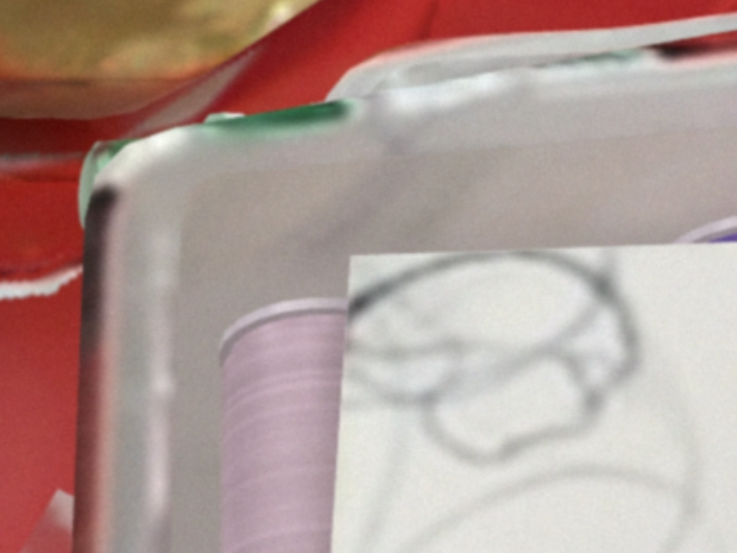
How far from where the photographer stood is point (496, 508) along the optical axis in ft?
0.655

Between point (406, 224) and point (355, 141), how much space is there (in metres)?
0.014

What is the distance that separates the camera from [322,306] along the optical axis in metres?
0.215

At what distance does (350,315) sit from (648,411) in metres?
0.031

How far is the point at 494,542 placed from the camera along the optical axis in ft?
0.649

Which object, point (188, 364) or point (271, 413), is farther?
point (188, 364)

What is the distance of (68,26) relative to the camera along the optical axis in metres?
0.281

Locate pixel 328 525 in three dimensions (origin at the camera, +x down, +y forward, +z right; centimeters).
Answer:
(2.4, 20.3, -0.4)

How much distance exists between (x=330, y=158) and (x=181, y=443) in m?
0.063

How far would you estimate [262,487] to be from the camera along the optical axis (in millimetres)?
207

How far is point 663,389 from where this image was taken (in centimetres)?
20.4

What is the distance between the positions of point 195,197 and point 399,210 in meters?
0.022

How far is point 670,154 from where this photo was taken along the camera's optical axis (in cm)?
21.9

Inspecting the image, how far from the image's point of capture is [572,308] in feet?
0.688

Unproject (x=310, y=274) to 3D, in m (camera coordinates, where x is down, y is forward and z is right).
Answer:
(0.000, 0.237, -0.007)

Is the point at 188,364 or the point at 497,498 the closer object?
the point at 497,498

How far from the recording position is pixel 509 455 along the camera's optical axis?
20.2 cm

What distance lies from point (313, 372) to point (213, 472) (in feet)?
0.205

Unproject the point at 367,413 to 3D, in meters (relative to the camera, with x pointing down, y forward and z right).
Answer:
(0.013, 0.206, 0.000)

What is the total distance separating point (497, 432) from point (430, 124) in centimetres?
3.5
